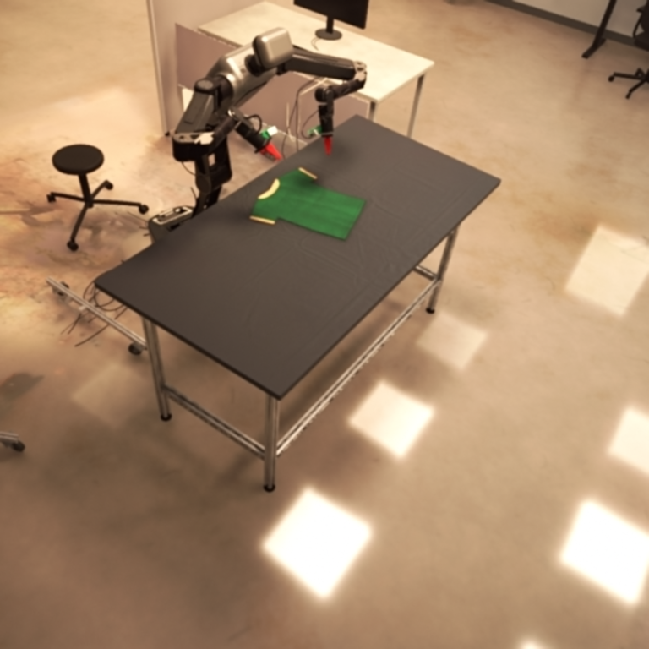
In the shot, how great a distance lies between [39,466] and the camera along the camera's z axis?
2.73 m

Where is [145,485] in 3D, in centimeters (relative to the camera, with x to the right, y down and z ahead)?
(-80.3, 72.3, 271.2)

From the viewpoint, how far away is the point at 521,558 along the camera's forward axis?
8.625 feet

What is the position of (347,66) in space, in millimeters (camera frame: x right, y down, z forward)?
(103, -1146, 2680)

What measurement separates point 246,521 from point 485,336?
68.81 inches

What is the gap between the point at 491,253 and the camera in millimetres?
4062

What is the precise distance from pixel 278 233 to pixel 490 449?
149.9 centimetres

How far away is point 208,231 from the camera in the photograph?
2526 mm

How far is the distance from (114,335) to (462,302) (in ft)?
6.71

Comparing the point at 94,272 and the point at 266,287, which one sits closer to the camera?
the point at 266,287

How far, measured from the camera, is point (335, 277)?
239.6cm

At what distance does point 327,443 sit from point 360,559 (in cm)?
57.9

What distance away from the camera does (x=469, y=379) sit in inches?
129.74

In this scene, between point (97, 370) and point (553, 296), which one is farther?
point (553, 296)

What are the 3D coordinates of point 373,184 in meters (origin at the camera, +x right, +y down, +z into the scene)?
(0.235, -0.664, 2.865)

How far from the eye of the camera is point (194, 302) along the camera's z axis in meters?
2.24

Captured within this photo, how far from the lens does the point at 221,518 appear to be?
8.653 feet

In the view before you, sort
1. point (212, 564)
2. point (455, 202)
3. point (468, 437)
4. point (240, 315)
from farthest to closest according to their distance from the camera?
1. point (468, 437)
2. point (455, 202)
3. point (212, 564)
4. point (240, 315)

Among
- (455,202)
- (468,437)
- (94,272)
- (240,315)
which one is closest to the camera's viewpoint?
(240,315)

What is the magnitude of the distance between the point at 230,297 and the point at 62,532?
49.52 inches

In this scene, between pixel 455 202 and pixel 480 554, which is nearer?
pixel 480 554

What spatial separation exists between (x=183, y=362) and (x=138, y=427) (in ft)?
1.44

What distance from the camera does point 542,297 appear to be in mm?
3803
